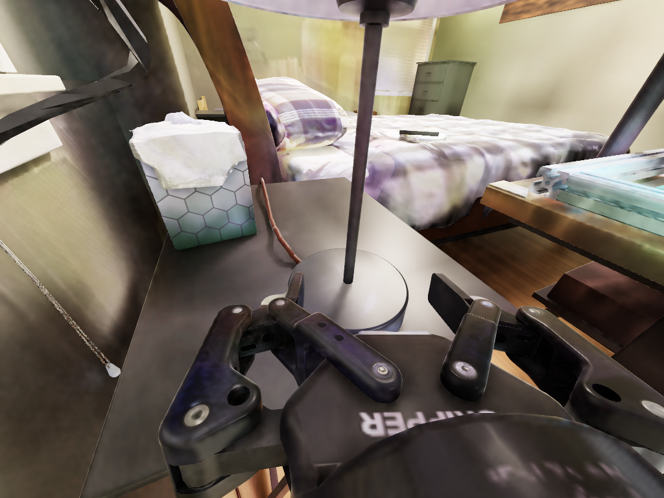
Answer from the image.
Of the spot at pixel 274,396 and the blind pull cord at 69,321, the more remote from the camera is the blind pull cord at 69,321.
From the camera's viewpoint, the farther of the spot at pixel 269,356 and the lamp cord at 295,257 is the lamp cord at 295,257.
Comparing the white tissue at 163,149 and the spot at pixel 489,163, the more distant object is the spot at pixel 489,163.
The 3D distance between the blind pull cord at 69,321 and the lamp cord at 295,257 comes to 26.3cm.
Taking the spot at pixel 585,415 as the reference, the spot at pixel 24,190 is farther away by 19.6cm.
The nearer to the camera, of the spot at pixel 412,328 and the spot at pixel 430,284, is the spot at pixel 430,284.
